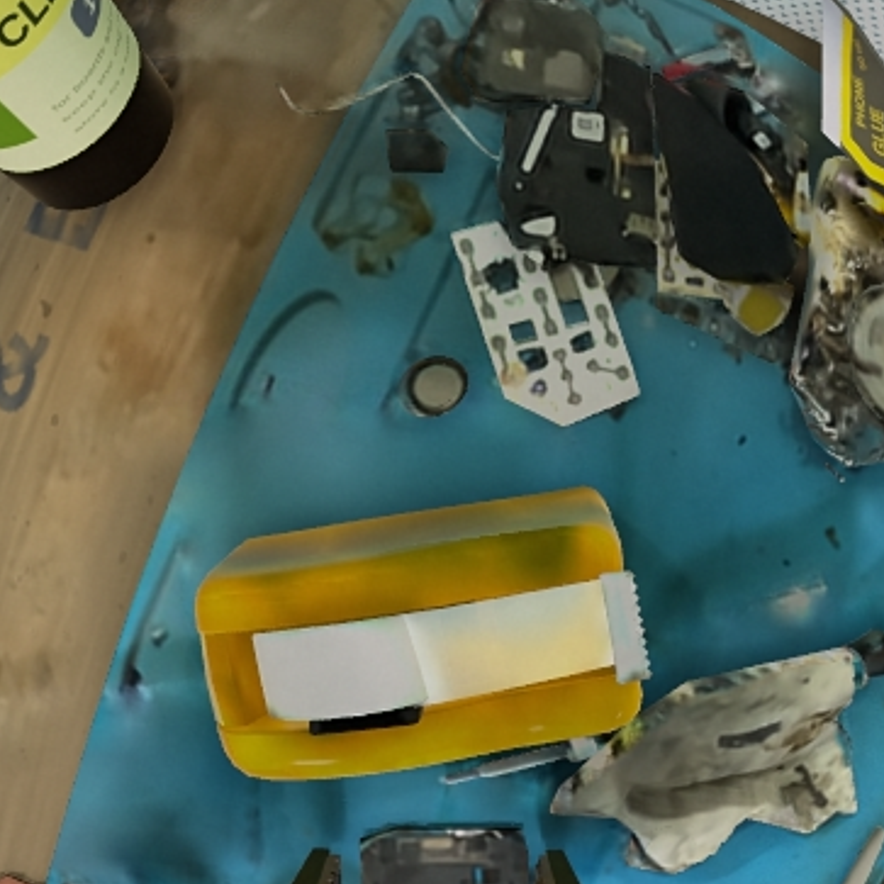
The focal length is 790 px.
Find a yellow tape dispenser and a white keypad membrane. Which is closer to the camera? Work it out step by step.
Yellow tape dispenser: pixel (544, 583), depth ~ 16.9 cm
White keypad membrane: pixel (571, 366), depth ~ 20.8 cm
Depths: 16.9 < 20.8
Closer: yellow tape dispenser
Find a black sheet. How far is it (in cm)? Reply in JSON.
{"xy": [753, 237], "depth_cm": 20.2}
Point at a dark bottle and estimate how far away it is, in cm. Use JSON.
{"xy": [66, 86], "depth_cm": 15.7}
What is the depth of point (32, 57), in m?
0.142
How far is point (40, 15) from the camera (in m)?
0.134
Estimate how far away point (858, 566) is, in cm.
21.0
